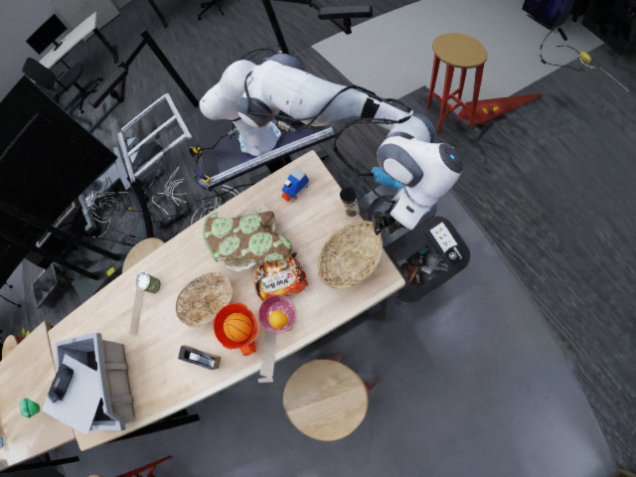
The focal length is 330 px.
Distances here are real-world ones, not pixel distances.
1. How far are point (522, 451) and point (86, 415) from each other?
Somewhere around 225.5 centimetres.
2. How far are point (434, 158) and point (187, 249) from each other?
Somewhere around 92.2 centimetres.
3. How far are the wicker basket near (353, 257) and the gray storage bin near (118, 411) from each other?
Somewhere around 98.5 centimetres.
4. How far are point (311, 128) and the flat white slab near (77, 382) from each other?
Somewhere around 141.7 centimetres.
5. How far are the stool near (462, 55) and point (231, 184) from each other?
Somewhere around 187.0 centimetres.
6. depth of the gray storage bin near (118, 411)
About 89.4 centimetres.
